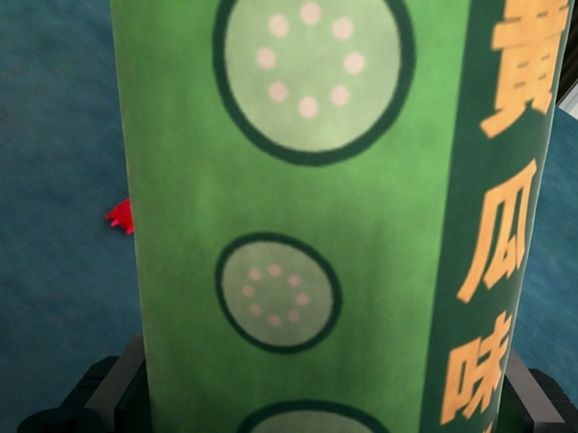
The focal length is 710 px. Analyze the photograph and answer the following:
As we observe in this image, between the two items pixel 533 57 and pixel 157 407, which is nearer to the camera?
pixel 533 57

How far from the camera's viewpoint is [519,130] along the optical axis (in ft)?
0.285

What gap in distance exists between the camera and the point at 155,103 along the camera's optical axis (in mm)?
88

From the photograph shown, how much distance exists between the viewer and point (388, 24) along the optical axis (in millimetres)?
73

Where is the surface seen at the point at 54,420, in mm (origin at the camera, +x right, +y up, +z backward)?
(-35, -30, -107)

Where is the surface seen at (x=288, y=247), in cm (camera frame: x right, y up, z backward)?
(0.0, -0.4, -8.6)

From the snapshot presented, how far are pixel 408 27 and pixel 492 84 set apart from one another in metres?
0.013

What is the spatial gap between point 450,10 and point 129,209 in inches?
15.44

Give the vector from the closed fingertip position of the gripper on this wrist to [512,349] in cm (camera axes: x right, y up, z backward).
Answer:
(3.9, 0.9, 0.9)

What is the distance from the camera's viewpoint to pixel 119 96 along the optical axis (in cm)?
9.9

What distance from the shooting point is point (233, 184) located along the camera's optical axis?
85 mm

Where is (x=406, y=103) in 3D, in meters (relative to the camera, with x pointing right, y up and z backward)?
(0.013, 0.012, -0.078)

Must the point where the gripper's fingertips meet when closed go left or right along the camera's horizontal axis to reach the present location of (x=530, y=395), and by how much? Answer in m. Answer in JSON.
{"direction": "right", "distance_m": 0.035}

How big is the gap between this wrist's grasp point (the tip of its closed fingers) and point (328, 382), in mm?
60

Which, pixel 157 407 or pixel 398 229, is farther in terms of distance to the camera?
pixel 157 407

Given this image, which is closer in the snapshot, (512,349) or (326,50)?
(326,50)

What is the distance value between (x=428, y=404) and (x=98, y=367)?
7.2 centimetres

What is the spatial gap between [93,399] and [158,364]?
17 millimetres

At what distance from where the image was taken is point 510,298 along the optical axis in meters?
0.103

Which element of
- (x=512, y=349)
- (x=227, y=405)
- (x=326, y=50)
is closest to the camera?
(x=326, y=50)

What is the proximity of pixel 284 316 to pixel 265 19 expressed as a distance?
0.037 meters

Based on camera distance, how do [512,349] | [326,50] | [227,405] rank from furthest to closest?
[512,349]
[227,405]
[326,50]

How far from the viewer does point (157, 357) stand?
4.36 inches

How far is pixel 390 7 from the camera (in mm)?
73

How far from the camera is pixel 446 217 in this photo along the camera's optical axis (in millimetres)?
86

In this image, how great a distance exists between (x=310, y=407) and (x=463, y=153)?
4.0 cm
